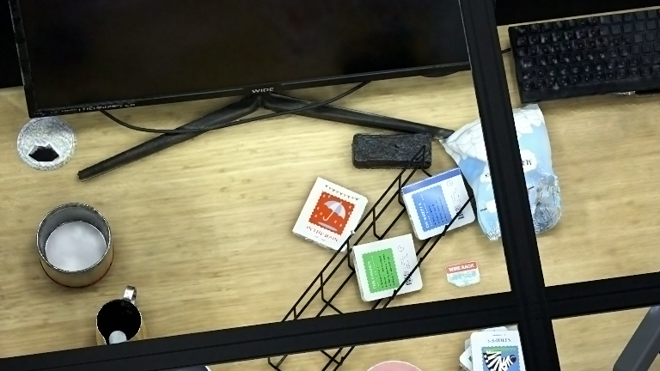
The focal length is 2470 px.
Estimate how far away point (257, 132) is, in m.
3.942
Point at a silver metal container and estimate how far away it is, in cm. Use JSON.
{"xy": [73, 236], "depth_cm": 384.3}
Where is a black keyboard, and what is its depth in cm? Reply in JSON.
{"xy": [580, 67], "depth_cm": 392.6}
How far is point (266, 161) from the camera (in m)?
3.925
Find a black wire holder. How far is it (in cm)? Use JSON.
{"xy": [374, 228], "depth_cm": 385.9}
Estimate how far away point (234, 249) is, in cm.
387.3
